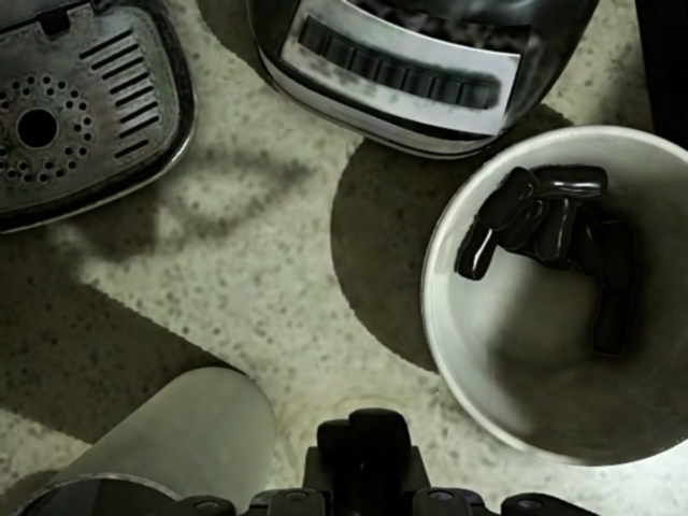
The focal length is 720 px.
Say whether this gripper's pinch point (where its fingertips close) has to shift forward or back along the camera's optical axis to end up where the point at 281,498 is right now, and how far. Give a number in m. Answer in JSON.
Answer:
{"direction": "back", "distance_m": 0.046}

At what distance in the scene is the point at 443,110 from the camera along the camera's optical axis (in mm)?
328

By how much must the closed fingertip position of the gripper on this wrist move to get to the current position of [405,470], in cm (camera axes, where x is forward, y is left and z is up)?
(-2.1, -1.0, 1.0)

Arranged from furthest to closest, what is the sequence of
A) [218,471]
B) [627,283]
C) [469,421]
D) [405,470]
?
[469,421] > [627,283] > [218,471] > [405,470]

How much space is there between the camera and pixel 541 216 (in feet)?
1.188

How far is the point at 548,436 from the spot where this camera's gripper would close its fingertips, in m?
0.175

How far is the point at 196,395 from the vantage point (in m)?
0.330

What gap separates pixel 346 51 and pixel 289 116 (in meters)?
0.093

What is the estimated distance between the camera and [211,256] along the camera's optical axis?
0.405 metres

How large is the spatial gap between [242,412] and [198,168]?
0.471ft

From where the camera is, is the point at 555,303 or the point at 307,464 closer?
the point at 307,464

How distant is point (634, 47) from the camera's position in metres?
0.399

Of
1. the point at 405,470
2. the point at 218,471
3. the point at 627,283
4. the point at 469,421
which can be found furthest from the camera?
the point at 469,421

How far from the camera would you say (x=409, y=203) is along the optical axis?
0.403 meters

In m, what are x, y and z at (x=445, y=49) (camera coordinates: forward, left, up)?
(0.302, -0.043, 0.088)

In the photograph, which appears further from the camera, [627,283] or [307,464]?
[627,283]

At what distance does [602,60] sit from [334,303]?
0.202 meters

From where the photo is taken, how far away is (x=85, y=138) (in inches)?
15.52

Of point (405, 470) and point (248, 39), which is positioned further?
point (248, 39)

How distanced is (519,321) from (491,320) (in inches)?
0.62

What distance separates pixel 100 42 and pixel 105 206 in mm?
89

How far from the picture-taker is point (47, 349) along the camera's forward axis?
0.407 meters

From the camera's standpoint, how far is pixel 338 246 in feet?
1.326

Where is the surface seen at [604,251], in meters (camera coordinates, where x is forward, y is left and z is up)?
(0.385, -0.140, 0.004)

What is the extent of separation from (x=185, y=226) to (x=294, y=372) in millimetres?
103

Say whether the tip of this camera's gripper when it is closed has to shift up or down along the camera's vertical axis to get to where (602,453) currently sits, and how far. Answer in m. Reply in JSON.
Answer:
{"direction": "down", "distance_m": 0.027}

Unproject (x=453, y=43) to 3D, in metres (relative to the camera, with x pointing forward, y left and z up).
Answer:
(0.300, -0.046, 0.090)
